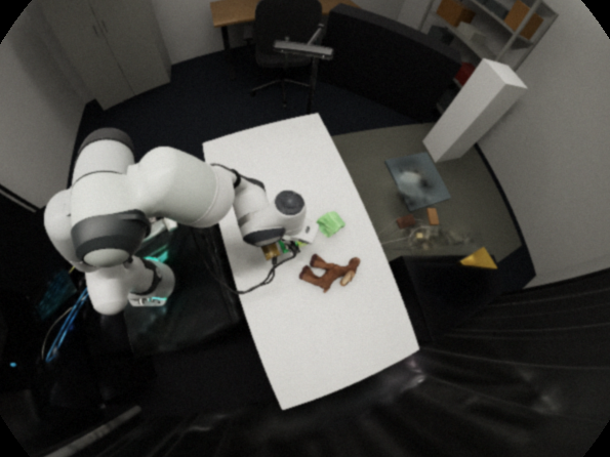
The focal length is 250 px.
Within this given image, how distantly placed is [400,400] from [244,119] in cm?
233.3

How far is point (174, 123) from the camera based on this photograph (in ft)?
6.545

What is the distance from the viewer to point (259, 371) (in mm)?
1435

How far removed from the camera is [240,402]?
1349 millimetres

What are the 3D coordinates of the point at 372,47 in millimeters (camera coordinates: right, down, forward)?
(589, -1584, 1700)

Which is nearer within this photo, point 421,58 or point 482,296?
point 482,296

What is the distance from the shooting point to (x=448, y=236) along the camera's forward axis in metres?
1.855

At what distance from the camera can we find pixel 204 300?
817 mm

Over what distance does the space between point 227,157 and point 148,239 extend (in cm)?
50.4

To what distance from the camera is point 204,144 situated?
107.7 centimetres

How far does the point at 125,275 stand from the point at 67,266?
86.9 cm

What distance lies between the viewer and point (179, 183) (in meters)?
0.300

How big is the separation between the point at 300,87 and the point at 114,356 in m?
2.719

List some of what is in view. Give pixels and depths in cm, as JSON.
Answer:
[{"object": "brown toy", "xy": [308, 274], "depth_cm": 90.8}]

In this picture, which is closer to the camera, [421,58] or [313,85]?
[313,85]

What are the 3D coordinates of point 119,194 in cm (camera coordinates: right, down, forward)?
(-23.9, -4.4, 25.4)

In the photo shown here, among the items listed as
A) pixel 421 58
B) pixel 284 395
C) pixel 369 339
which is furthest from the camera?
pixel 421 58

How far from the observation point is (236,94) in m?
2.149
